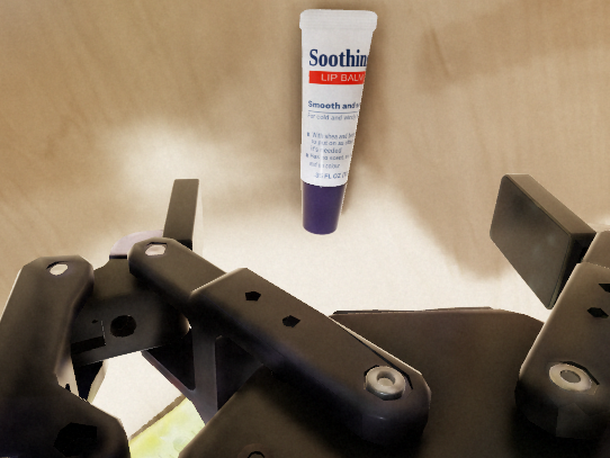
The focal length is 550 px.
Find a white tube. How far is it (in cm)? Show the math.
Position in the image: (341, 36)
Edges: (338, 10), (338, 185)
Apparent size = 185 − 10 = 175 px
Actual size ≈ 6.3 cm
Distance from the camera = focal length × actual size ÷ apparent size = 550 × 6.3 ÷ 175 = 19.8 cm
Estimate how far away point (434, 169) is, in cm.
22.7
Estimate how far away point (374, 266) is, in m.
0.250
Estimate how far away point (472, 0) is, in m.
0.196
